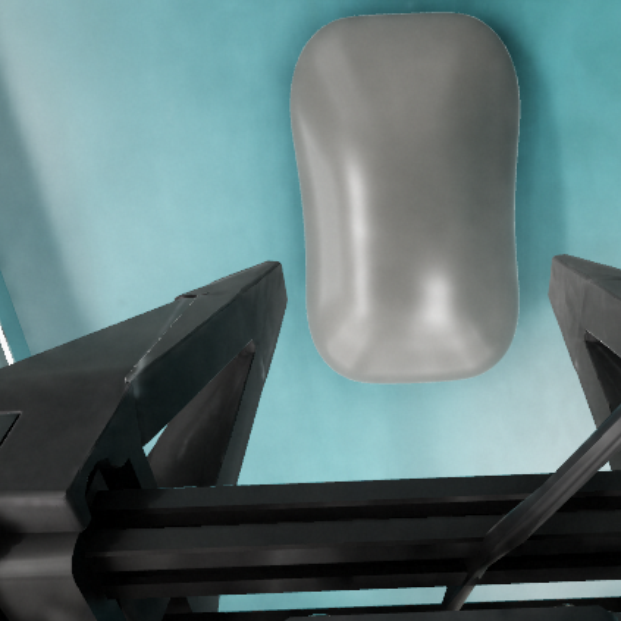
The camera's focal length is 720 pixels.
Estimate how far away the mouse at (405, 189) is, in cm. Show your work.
True size ≈ 10.2 cm
Opposite edges: (405, 13), (405, 383)
Size in the image = 383 − 13 = 370 px
Depth = focal length × true size / size in the image = 720 × 10.2 / 370 = 19.8 cm
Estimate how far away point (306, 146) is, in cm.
19.5
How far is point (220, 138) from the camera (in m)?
0.217
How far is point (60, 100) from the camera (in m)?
0.213
